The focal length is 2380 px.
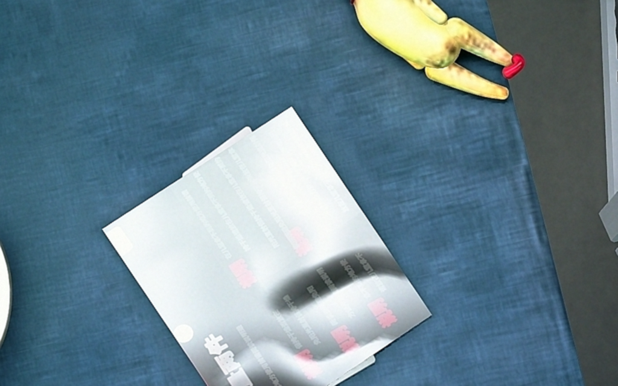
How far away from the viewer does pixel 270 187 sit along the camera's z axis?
4.149 feet

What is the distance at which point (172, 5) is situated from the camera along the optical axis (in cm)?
128.5

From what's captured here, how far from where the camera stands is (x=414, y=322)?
4.111 ft

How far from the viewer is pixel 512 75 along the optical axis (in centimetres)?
126.2

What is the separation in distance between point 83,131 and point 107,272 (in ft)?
0.254

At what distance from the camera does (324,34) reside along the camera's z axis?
1.283 meters

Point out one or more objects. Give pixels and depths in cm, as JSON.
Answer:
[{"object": "yellow rubber chicken", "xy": [428, 45], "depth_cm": 125.6}, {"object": "printed leaflet", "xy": [246, 272], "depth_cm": 125.7}]

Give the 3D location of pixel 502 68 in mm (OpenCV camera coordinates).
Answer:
(104, -67, 1281)

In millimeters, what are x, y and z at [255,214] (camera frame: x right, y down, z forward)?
(-28, 11, 1262)

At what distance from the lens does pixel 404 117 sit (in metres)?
1.275

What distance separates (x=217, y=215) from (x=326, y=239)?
0.059 meters

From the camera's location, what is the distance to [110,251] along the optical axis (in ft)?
4.136

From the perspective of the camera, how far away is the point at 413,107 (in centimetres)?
127.6

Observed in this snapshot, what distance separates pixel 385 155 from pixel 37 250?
0.629ft

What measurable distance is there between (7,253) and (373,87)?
0.214 metres
